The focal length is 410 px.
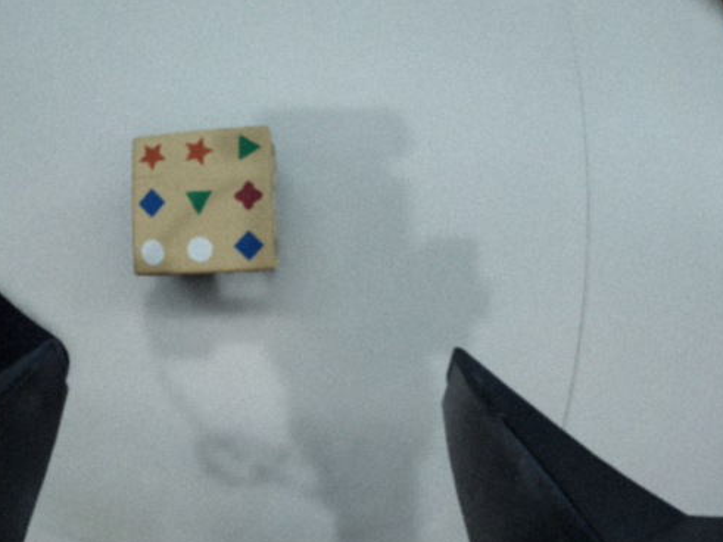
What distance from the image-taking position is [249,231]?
150mm

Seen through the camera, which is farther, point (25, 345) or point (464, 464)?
point (25, 345)

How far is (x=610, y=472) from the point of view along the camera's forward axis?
0.165 ft

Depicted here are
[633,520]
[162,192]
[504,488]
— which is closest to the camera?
[633,520]

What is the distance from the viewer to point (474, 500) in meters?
0.070

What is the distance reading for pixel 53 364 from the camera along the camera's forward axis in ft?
0.229

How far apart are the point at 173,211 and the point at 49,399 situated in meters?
0.094

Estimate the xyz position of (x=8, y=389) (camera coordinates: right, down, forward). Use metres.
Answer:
(-0.065, 0.024, 0.054)

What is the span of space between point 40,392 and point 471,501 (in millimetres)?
90

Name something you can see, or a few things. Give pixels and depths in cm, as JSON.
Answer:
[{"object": "wooden cube", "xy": [193, 218], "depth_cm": 14.6}]

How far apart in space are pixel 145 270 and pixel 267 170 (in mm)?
62

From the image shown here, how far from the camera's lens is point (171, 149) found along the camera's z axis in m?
0.143

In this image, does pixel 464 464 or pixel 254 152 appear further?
pixel 254 152

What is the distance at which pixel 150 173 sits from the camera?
0.465ft

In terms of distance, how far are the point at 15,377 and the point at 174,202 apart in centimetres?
10.0

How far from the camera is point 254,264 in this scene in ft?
0.493

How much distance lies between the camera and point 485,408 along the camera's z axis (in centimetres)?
6.9

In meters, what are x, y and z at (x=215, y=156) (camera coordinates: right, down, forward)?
(-0.055, -0.044, 0.146)
